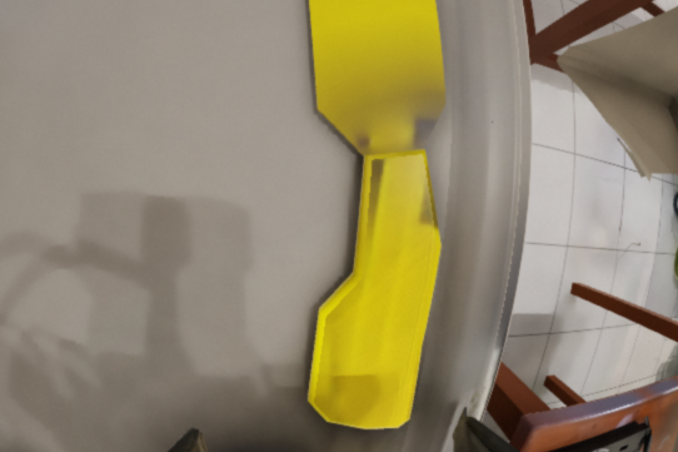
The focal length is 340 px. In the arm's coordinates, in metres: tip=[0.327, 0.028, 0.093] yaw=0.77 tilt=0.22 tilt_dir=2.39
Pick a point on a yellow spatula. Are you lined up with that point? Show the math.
Yellow spatula: at (373, 351)
Spot straight below the gripper: (328, 377)
Offset right in the image ≈ 0.018 m
Offset up in the image ≈ 0.012 m
Image right, in the arm's axes = (cos(yaw), sin(yaw)) = (cos(0.77), sin(0.77)) = (0.718, 0.696)
Image up, in the arm's axes = (-sin(yaw), cos(yaw)) = (-0.696, 0.718)
Move = offset right × image right + offset up × image up = 0.018 × (0.718, 0.696) + 0.012 × (-0.696, 0.718) = (0.005, 0.021) m
Goal = tip + move = (0.327, 0.028) + (0.005, 0.021) = (0.332, 0.049) m
Distance to move = √(0.005² + 0.021²) = 0.022 m
Lined up (within 0.02 m)? 0.022 ≥ 0.02, so no
